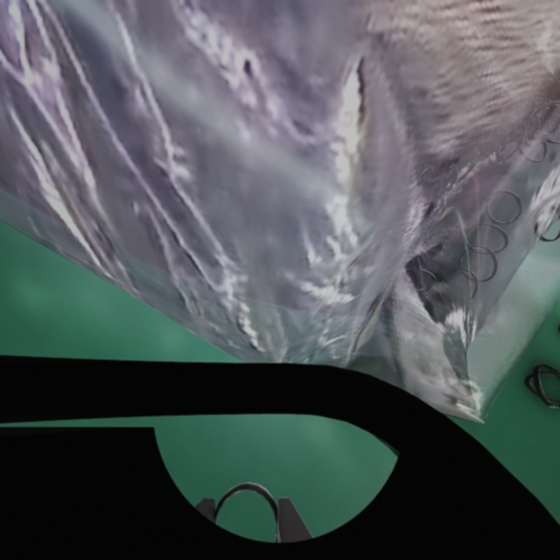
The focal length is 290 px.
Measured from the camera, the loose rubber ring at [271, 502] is 10 centimetres away.
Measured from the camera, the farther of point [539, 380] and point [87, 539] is point [539, 380].
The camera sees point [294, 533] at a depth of 8 centimetres.
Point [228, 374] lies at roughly 2 centimetres from the camera.
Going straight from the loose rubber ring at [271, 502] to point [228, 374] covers 11 centimetres.
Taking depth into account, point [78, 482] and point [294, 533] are 9 centimetres apart.
